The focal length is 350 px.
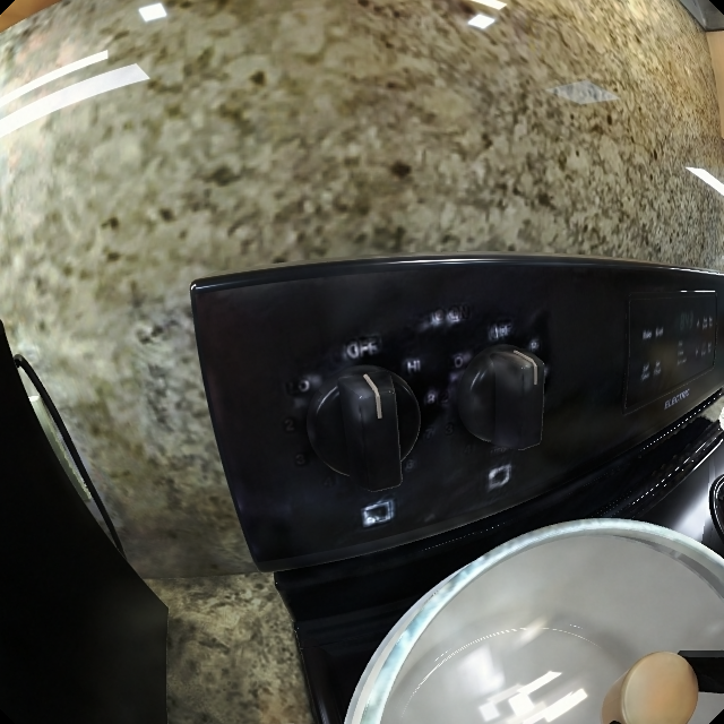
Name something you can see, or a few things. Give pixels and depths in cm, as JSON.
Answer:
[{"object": "range knob", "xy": [489, 399], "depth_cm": 15.5}]

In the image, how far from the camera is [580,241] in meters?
0.273

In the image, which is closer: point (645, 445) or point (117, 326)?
point (117, 326)

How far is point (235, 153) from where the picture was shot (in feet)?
0.592

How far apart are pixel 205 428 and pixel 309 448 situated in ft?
0.481

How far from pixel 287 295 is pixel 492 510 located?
169 millimetres

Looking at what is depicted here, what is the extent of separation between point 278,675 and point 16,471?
0.288 metres

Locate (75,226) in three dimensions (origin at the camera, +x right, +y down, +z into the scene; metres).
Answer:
(-0.195, -0.092, 0.165)

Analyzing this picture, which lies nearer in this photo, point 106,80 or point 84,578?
point 106,80

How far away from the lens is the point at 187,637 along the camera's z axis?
253 mm

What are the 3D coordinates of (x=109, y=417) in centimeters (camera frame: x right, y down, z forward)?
(-20.6, 4.6, 22.6)

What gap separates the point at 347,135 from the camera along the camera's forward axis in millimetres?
193

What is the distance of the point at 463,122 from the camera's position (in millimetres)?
205

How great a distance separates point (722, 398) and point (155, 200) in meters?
0.791

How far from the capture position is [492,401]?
155 mm

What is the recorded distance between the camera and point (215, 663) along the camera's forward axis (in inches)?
9.10

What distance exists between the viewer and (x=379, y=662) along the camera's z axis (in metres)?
0.128

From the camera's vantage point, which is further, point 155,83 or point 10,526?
point 155,83
